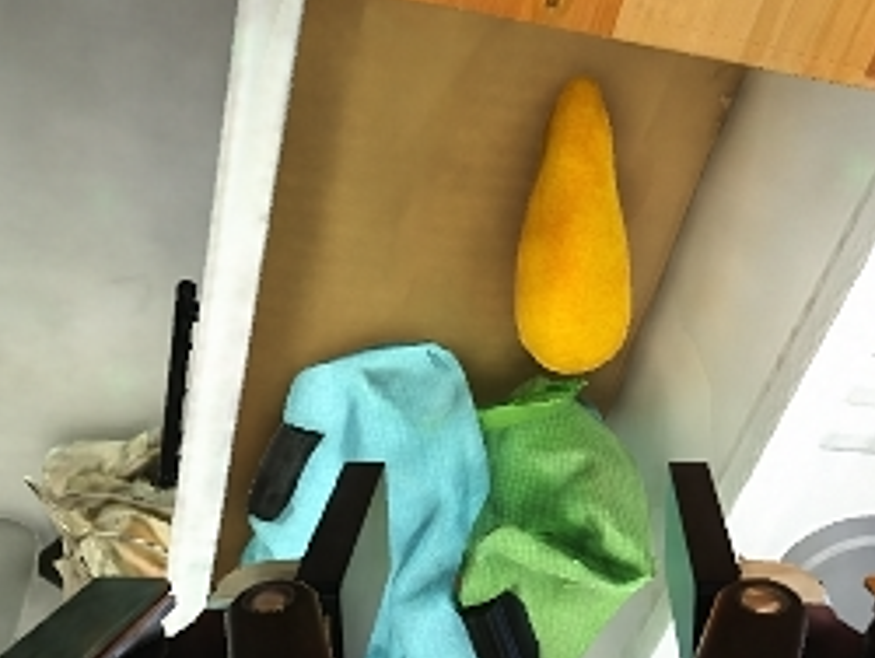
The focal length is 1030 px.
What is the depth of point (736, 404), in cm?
32.6
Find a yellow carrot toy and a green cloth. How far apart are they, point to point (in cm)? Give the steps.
Yellow carrot toy: at (561, 316), depth ≈ 33.7 cm
Green cloth: at (526, 642), depth ≈ 35.1 cm
Gap across the image ≈ 11.3 cm
Depth gap = 35.1 - 33.7 = 1.4 cm
Straight-line distance = √(gap across the image² + depth gap²) = √(11.3² + 1.4²) = 11.4 cm
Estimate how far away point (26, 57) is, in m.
0.77
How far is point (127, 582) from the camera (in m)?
0.13
